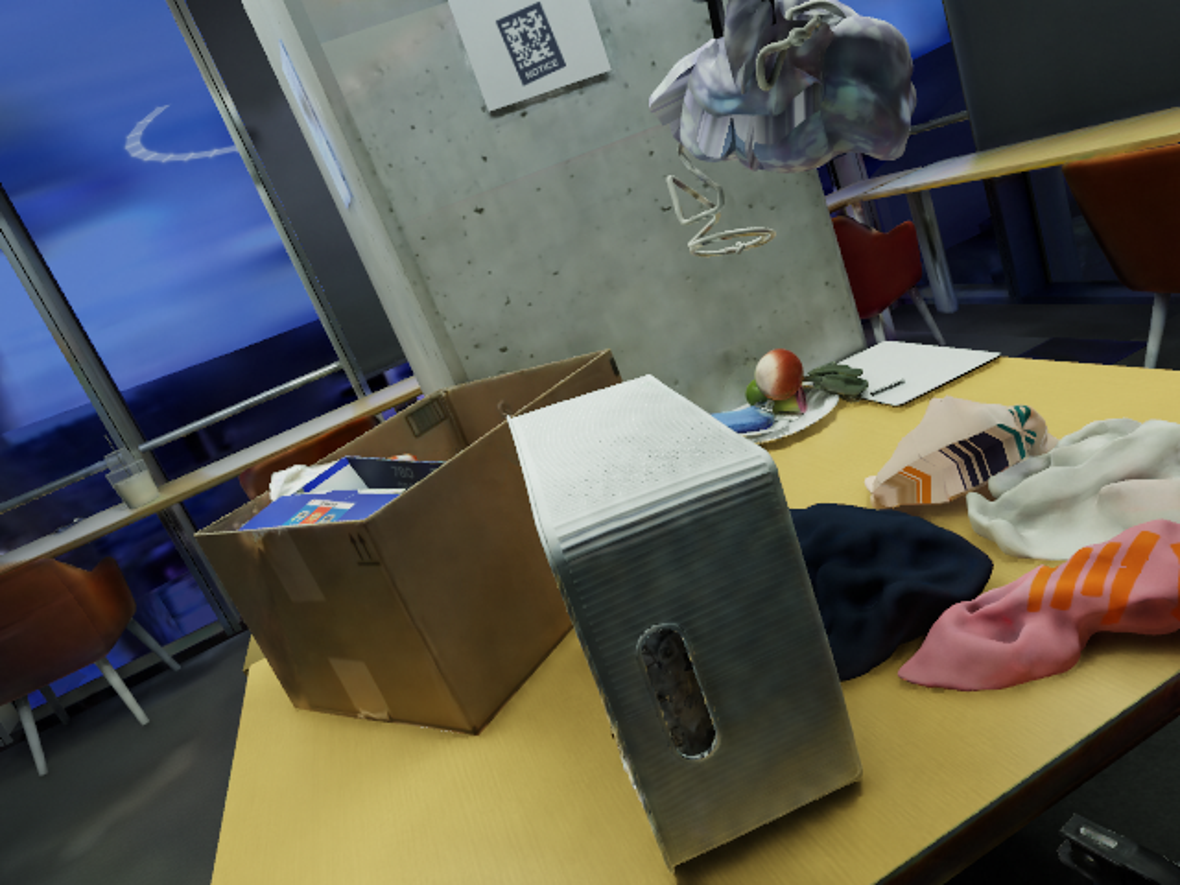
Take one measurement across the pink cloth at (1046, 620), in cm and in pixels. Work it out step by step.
Real size ≈ 8.1 cm
Endpoints: (1028, 573), (1065, 671)
Apparent size = sqrt((1065 - 1028)^2 + (671 - 573)^2) = 105 px
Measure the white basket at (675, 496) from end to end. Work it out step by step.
Real size ≈ 40.3 cm
Endpoints: (616, 385), (774, 820)
Apparent size = sqrt((774 - 616)^2 + (820 - 385)^2) = 463 px
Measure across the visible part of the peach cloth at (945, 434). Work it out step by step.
Real size ≈ 10.7 cm
Endpoints: (929, 403), (975, 490)
Apparent size = sqrt((975 - 929)^2 + (490 - 403)^2) = 98 px
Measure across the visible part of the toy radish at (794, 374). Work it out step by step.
Real size ≈ 18.4 cm
Endpoints: (754, 373), (862, 378)
Apparent size = sqrt((862 - 754)^2 + (378 - 373)^2) = 108 px
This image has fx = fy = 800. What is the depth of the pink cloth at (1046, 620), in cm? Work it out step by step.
Depth = focal length * real size / apparent size = 800 * 8.1 / 105 = 61.7 cm
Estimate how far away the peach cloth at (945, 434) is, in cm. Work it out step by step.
Depth = focal length * real size / apparent size = 800 * 10.7 / 98 = 87.3 cm
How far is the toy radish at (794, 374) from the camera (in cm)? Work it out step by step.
Depth = focal length * real size / apparent size = 800 * 18.4 / 108 = 136.3 cm
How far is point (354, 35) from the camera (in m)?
1.17
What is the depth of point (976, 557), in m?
0.73
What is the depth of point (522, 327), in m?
1.32
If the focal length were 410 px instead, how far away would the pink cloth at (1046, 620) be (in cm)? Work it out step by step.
Depth = focal length * real size / apparent size = 410 * 8.1 / 105 = 31.6 cm
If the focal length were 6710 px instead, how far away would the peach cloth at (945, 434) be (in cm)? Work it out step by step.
Depth = focal length * real size / apparent size = 6710 * 10.7 / 98 = 732.6 cm
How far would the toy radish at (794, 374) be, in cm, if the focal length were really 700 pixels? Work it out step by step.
Depth = focal length * real size / apparent size = 700 * 18.4 / 108 = 119.3 cm
